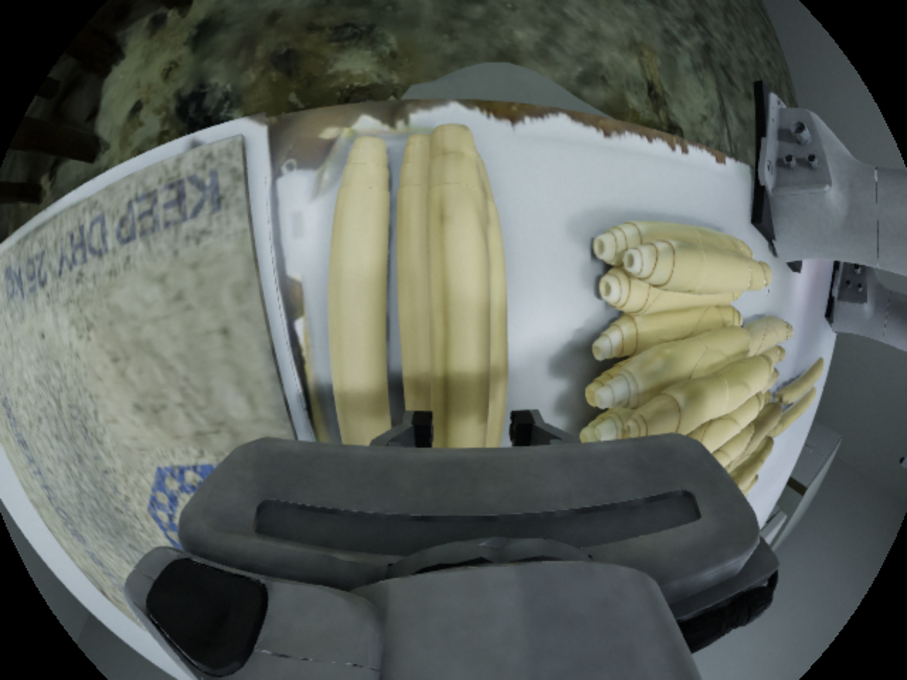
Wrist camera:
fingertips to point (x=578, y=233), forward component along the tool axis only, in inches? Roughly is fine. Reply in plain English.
Projected onto the approach axis, the distance from the fingertips to point (x=578, y=233) comes to 2in.
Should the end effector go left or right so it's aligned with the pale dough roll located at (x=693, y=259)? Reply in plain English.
Measured against the claw, the pale dough roll located at (x=693, y=259) lies right.
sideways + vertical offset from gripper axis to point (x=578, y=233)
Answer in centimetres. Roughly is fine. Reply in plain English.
The alignment correction needed for point (x=578, y=233) in the tool frame is 7cm to the right and 10cm up.
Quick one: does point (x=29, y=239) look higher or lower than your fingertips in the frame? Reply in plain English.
In the frame, point (x=29, y=239) appears higher than the fingertips.
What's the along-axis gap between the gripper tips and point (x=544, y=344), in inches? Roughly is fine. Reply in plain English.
In the pointing direction, the distance still to close between the jaws and point (x=544, y=344) is 2in.
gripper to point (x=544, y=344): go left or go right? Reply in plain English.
In this image, point (x=544, y=344) sits on the gripper's right.
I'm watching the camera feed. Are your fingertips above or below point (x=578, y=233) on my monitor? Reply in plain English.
In the picture, the fingertips are below point (x=578, y=233).
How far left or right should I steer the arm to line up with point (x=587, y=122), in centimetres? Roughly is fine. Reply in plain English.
The horizontal offset in the image from the tool tip to point (x=587, y=122) is 8cm to the right.
